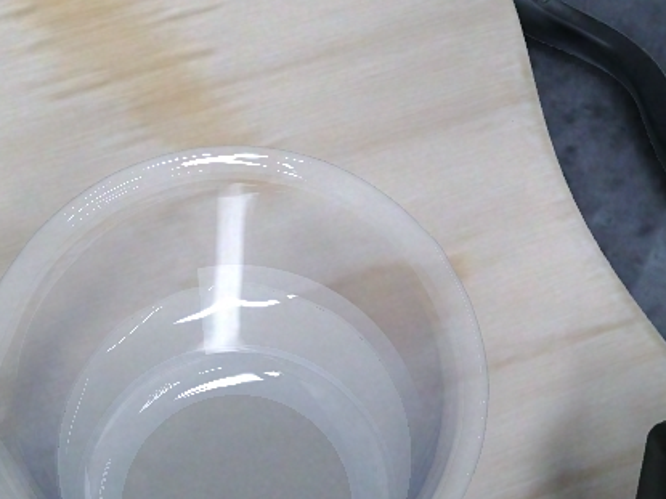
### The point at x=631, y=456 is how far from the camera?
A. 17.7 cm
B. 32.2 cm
A. 17.7 cm

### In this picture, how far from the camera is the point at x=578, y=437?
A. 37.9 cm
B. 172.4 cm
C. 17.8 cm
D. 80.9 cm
C. 17.8 cm

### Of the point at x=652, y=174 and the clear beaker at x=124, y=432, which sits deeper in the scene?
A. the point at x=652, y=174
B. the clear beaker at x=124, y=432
A. the point at x=652, y=174

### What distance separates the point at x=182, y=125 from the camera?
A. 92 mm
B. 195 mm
B. 195 mm

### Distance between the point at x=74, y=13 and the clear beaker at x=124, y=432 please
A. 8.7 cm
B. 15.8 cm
A. 8.7 cm

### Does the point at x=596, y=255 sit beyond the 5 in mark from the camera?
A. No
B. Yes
B. Yes

